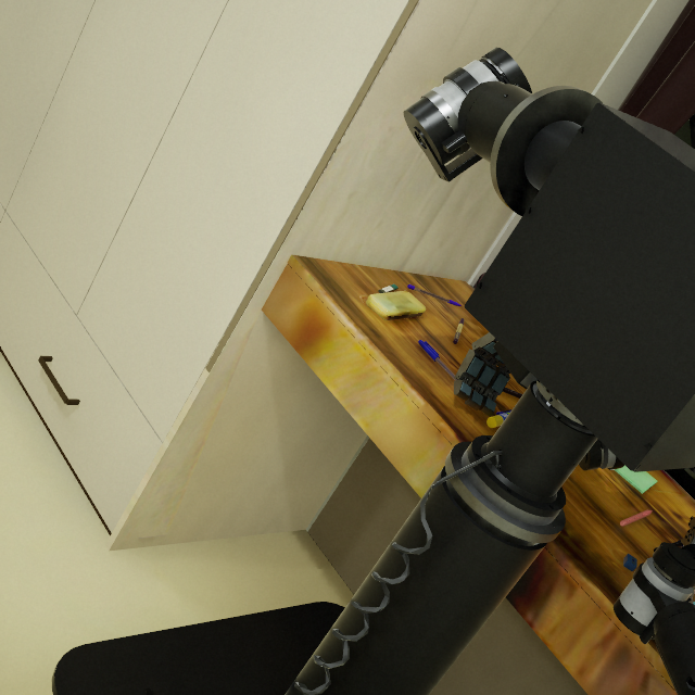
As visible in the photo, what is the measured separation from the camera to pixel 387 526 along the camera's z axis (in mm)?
2574

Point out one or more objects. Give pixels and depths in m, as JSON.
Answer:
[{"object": "pale yellow case", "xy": [386, 302], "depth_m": 2.017}]

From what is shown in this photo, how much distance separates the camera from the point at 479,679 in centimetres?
237.1

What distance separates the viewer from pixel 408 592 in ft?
4.315

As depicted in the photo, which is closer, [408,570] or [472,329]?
[408,570]

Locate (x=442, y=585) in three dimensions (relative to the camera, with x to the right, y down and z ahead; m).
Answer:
(0.115, 0.288, 1.292)

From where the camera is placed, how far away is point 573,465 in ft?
4.119

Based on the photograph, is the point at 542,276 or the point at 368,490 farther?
the point at 368,490

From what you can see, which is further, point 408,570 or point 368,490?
point 368,490

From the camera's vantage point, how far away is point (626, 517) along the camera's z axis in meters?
1.823

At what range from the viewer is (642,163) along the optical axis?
1116 millimetres

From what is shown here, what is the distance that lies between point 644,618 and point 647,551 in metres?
0.457

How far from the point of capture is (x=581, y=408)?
115.2 centimetres

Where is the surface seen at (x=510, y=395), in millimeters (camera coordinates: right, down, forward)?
(307, 91, 2009)

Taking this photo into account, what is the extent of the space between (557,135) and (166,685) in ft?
3.098

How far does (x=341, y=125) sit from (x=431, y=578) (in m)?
0.917

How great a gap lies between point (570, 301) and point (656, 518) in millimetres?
853

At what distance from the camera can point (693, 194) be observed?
3.531 ft
